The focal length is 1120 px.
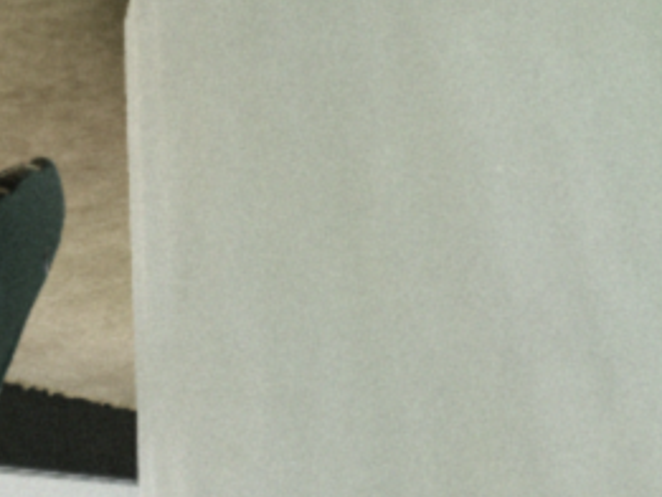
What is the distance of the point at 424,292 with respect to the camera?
0.181m

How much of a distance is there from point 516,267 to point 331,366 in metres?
0.035

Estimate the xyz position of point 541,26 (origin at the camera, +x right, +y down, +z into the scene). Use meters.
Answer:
(0.036, -0.037, 0.185)

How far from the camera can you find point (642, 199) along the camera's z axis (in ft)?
0.568

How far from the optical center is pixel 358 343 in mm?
185

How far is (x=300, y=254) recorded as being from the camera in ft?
0.642

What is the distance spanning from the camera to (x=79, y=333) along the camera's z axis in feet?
1.957

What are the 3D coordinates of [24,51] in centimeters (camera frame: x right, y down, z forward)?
(-8.5, -5.5, 31.0)

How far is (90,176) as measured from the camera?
0.401m

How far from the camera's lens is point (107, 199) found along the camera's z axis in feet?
1.394

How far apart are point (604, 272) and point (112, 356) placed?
515 millimetres

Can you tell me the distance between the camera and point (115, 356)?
656 millimetres

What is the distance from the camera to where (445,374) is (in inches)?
6.91

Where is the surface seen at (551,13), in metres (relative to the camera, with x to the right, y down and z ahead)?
(0.038, -0.040, 0.186)

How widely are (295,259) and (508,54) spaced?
0.051m

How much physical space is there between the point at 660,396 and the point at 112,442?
0.641 meters

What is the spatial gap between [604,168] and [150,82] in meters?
0.114
